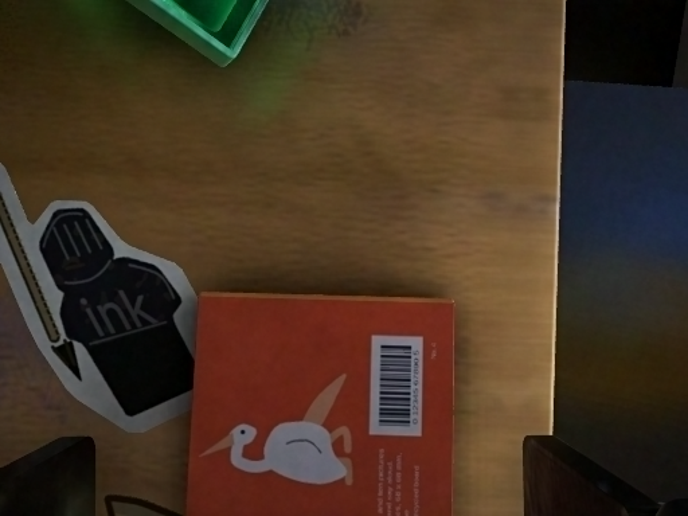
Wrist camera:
The picture puts the spot at (563, 23) at a depth of 15.6 centimeters.
Seen from the camera, the spot at (264, 30) lies at a depth of 15.6 centimeters.
In camera coordinates, the spot at (116, 407) has a depth of 15.0 centimeters.
The distance from the camera to the spot at (398, 231) comes out to 15.2 centimeters.
In this image, the depth of the spot at (477, 206) is roughly 15.3 centimeters.
The distance from the camera to the spot at (440, 26) is 15.5 centimeters.
The actual distance between the spot at (31, 317) and the spot at (398, 231) is close to 11.1 centimeters.
